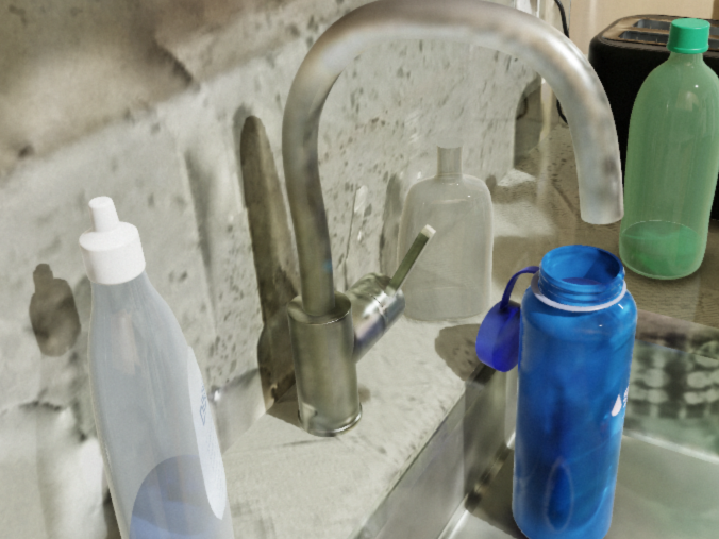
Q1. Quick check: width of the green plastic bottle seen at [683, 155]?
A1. About 9 cm, judging by the image.

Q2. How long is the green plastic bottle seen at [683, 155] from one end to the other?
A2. I'd say 22 cm.

